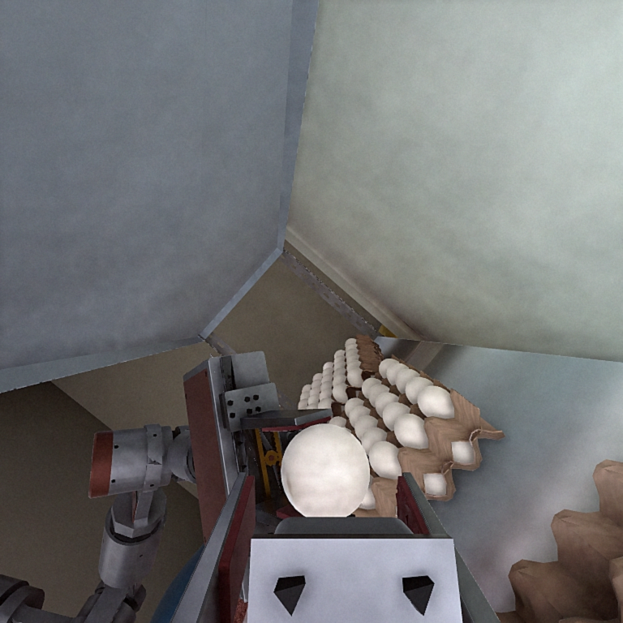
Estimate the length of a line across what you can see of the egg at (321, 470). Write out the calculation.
Real size ≈ 4.0 cm
Edges: (280, 470), (369, 470)
Size in the image = 369 - 280 = 89 px
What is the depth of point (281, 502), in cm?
20.9
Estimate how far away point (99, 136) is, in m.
0.214
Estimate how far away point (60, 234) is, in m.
0.248
